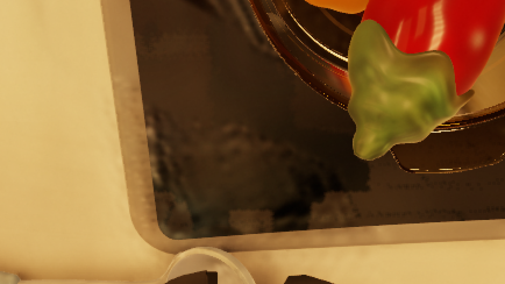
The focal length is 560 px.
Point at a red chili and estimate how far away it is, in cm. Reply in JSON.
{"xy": [410, 54], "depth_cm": 9.9}
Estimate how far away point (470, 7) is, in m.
0.100
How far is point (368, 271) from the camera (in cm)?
18.3
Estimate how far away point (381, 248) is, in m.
0.181
